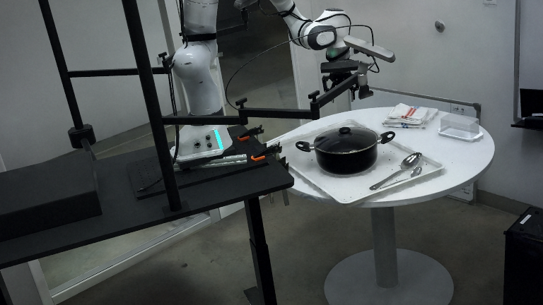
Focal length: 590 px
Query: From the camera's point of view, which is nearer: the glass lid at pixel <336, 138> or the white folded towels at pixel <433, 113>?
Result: The glass lid
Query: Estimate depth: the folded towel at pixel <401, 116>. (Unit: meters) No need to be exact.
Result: 2.5 m
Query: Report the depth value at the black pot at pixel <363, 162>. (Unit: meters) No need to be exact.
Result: 2.2 m
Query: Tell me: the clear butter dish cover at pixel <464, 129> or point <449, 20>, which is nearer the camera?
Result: The clear butter dish cover at pixel <464, 129>
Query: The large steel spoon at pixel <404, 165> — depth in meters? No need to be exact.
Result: 2.2 m
